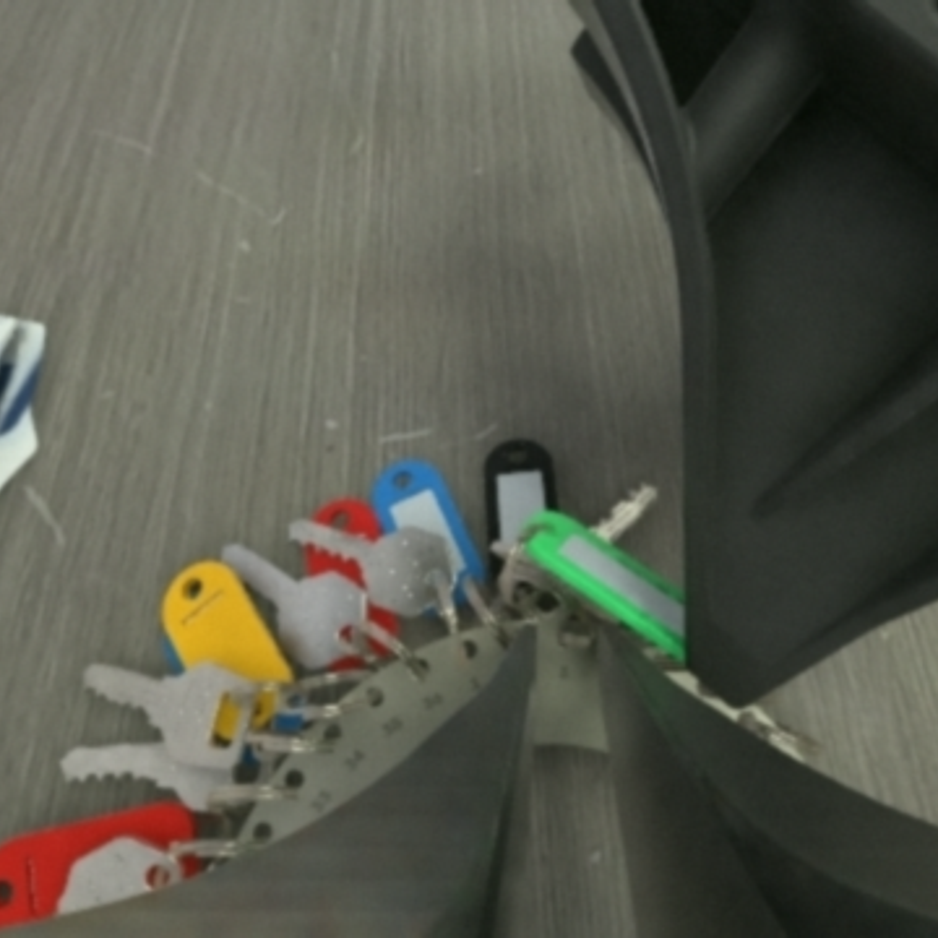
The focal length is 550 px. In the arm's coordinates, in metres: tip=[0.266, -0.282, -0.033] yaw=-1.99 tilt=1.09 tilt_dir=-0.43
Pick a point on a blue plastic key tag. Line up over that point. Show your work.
Blue plastic key tag: at (433, 506)
Going straight down, the gripper lands at: (557, 648)
Offset right in the image ≈ -0.038 m
Offset up in the image ≈ 0.040 m
Image right, in the arm's axes = (cos(yaw), sin(yaw)) = (cos(-1.99), sin(-1.99)) = (-0.407, -0.913)
Image up, in the arm's axes = (-sin(yaw), cos(yaw)) = (0.913, -0.407)
Move = offset right × image right + offset up × image up = -0.038 × (-0.407, -0.913) + 0.040 × (0.913, -0.407) = (0.052, 0.018) m
Target = tip + move = (0.266, -0.282) + (0.052, 0.018) = (0.318, -0.264) m
Distance to move = √(0.052² + 0.018²) = 0.055 m
Already lined up (within 0.02 m)? 0.055 ≥ 0.02, so no
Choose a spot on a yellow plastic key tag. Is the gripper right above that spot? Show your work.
Yellow plastic key tag: at (251, 644)
Going straight down, the gripper lands at: (557, 648)
Offset right in the image ≈ -0.080 m
Offset up in the image ≈ 0.000 m
Image right, in the arm's axes = (cos(yaw), sin(yaw)) = (cos(-1.99), sin(-1.99)) = (-0.407, -0.913)
Image up, in the arm's axes = (-sin(yaw), cos(yaw)) = (0.913, -0.407)
Move = offset right × image right + offset up × image up = -0.080 × (-0.407, -0.913) + 0.000 × (0.913, -0.407) = (0.033, 0.073) m
Target = tip + move = (0.266, -0.282) + (0.033, 0.073) = (0.299, -0.209) m
Distance to move = √(0.033² + 0.073²) = 0.080 m
Lined up (within 0.02 m)? 0.080 ≥ 0.02, so no
